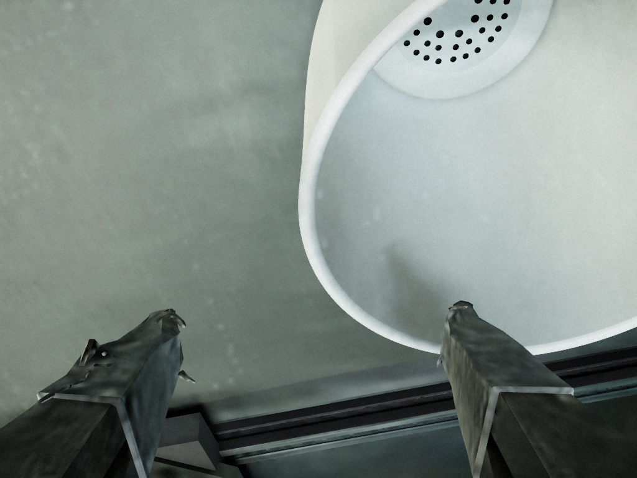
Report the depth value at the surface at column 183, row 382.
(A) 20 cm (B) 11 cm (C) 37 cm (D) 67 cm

(C) 37 cm

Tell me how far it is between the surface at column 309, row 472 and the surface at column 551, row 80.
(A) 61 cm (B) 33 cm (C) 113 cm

(B) 33 cm

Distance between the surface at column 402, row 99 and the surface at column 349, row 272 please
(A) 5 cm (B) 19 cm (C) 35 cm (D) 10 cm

(D) 10 cm

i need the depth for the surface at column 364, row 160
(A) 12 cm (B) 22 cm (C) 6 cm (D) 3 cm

(B) 22 cm

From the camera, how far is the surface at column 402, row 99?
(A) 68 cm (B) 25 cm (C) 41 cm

(B) 25 cm

